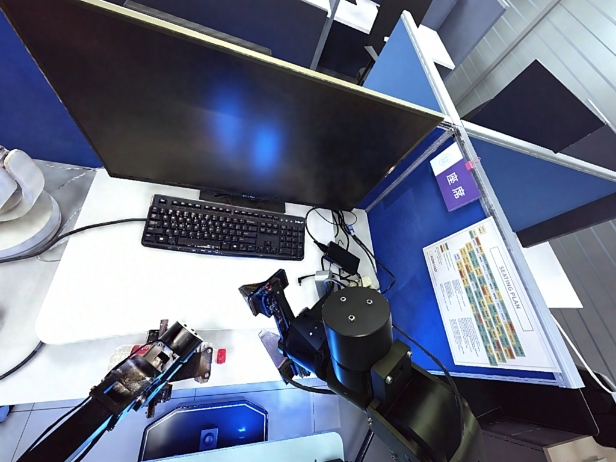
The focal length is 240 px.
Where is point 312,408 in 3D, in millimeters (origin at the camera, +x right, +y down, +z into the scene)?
(24, 950, 1279)

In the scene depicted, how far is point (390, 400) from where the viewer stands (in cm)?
19.9

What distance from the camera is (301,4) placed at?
0.552 m

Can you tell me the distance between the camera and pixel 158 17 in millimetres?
542

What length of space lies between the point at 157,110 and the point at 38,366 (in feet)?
1.974

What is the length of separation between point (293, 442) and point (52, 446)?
53.9 cm

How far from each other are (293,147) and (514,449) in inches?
62.94

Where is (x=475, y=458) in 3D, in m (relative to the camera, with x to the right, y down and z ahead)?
(0.123, 0.166, 0.175)

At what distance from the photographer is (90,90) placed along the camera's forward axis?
36.2cm

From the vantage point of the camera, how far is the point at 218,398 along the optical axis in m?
1.140

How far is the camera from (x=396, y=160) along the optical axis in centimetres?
52.7

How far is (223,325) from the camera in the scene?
612 millimetres

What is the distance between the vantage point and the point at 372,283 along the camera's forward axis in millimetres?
846

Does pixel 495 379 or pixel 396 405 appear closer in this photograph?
pixel 396 405

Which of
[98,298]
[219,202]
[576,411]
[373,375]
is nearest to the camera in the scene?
[373,375]

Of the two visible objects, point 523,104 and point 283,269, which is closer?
point 283,269

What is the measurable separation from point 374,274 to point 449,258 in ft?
1.046
